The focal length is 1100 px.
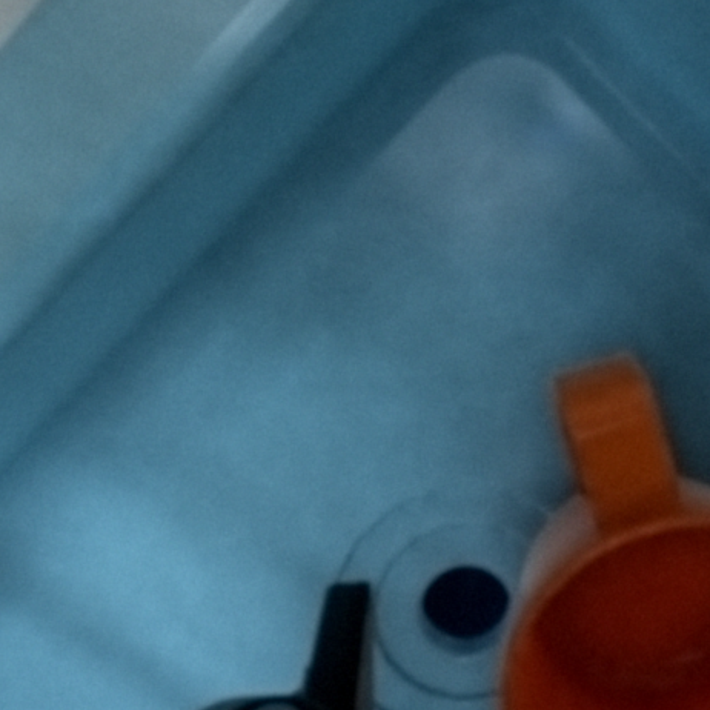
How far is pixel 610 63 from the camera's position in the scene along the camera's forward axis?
17.3cm

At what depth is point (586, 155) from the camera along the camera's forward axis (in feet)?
0.587

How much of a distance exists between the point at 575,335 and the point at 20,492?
3.93 inches

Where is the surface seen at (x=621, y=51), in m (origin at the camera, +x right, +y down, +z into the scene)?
(0.042, -0.047, 0.169)

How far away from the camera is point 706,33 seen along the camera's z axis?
14.2cm

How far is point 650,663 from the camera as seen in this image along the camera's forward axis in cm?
19.2

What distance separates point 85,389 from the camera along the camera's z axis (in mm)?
187

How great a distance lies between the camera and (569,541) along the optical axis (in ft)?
0.510

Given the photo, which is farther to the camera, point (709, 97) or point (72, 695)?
point (72, 695)

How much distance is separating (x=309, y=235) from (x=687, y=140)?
6.4cm

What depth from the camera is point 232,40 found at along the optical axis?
131 millimetres

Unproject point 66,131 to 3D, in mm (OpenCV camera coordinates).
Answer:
(-34, -27, 135)

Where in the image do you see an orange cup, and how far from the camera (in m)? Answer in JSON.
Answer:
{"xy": [629, 652], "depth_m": 0.192}

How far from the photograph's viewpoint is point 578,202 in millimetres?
180

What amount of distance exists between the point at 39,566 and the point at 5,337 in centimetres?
7.2

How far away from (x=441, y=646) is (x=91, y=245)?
0.104 m

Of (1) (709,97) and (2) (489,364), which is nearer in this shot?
(1) (709,97)

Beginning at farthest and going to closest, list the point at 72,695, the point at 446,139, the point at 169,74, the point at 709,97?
the point at 72,695
the point at 446,139
the point at 709,97
the point at 169,74
